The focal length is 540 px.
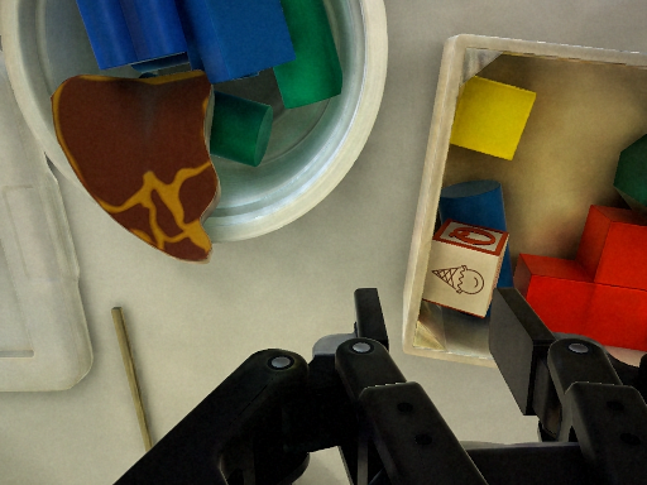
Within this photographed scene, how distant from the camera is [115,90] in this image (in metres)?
0.225

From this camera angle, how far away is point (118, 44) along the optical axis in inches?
8.18

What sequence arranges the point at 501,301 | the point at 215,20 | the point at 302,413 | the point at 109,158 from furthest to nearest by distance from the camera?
the point at 109,158 → the point at 215,20 → the point at 501,301 → the point at 302,413

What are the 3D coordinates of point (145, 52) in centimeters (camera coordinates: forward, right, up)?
(21.4, -7.0, 7.5)

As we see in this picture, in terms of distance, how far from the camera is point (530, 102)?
0.737 ft

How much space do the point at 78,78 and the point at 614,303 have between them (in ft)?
0.830

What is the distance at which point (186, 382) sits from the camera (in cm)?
33.6

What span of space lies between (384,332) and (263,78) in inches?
6.49

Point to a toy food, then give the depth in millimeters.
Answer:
(134, 178), 219 millimeters

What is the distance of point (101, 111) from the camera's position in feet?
0.732

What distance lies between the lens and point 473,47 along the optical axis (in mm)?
194

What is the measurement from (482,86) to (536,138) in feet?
0.162

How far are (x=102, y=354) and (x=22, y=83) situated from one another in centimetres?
17.7

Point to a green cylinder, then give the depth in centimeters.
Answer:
[248, 143], 24.2 centimeters

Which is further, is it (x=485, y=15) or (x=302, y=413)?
(x=485, y=15)

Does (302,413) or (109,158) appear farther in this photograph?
(109,158)

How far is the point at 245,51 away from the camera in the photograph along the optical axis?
20.6 cm

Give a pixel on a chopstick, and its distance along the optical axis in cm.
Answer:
(145, 433), 34.7 cm

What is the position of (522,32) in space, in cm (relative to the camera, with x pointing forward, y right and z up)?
(24.7, 9.0, 9.5)

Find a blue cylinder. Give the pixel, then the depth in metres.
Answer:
(474, 198), 0.240 metres

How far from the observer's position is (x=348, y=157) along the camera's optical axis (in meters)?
0.215
